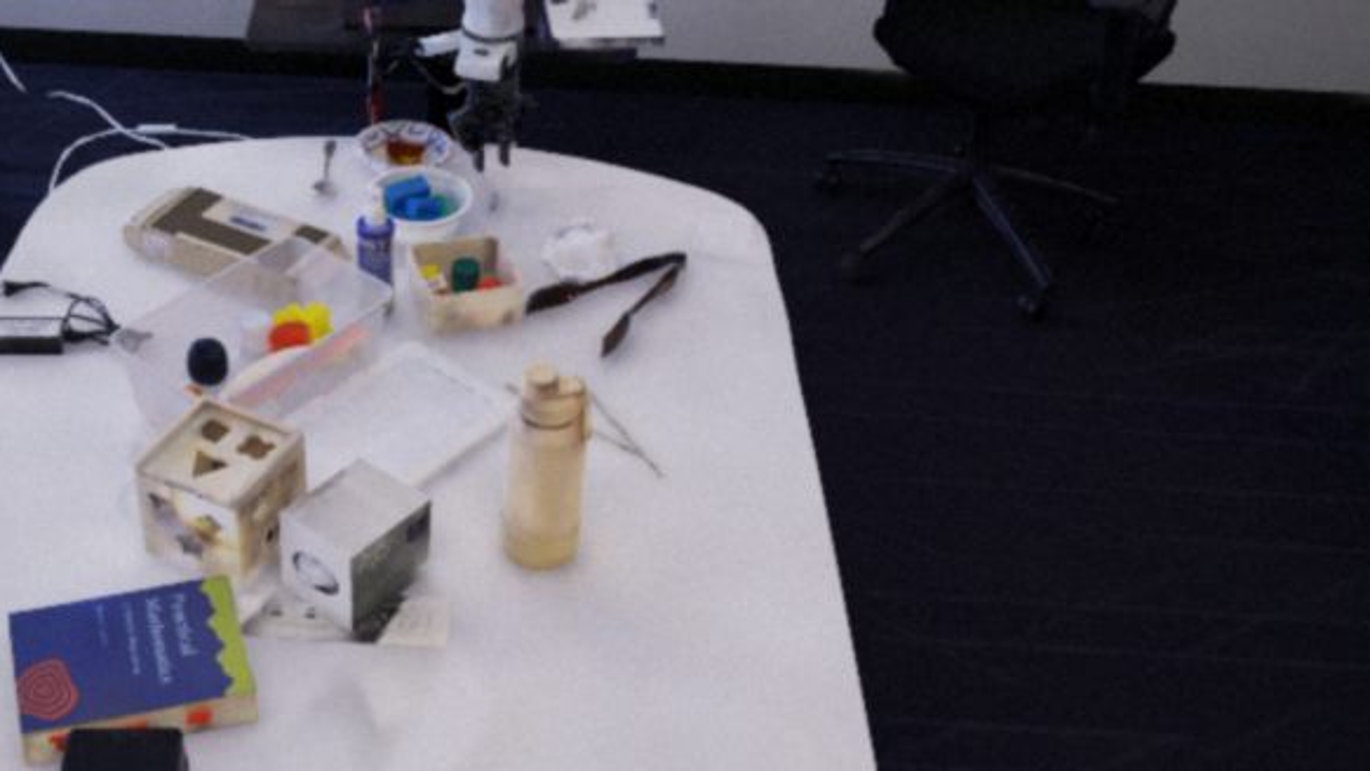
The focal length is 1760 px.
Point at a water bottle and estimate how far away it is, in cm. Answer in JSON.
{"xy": [529, 464], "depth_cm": 195.8}
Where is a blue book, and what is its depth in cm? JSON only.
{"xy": [158, 633], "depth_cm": 191.2}
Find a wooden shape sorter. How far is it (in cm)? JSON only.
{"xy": [236, 464], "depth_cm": 198.9}
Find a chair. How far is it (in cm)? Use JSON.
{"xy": [1058, 76], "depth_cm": 358.8}
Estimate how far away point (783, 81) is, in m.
4.365
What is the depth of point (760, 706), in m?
1.921
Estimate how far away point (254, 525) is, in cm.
198.8
